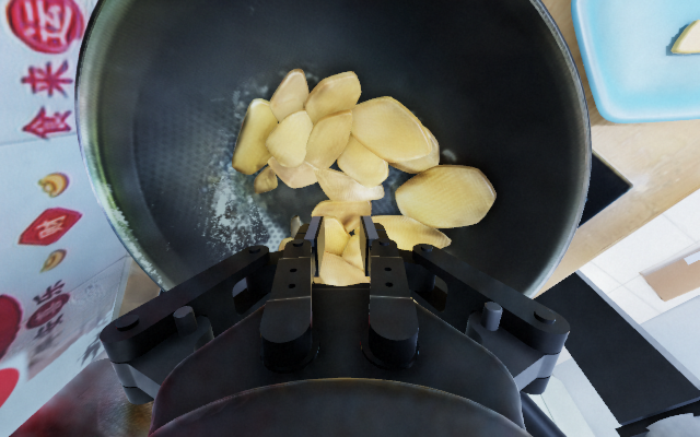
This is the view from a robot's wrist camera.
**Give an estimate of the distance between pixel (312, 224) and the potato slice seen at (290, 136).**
9.7 centimeters

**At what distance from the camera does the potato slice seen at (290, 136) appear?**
20.3 centimeters

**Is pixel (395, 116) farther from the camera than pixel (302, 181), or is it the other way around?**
Pixel (302, 181)

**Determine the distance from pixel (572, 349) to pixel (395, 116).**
77.2 centimeters

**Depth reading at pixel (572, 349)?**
60.7 centimeters

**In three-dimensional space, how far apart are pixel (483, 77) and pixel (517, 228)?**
10.4 centimeters

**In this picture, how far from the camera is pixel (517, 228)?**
17.7 centimeters

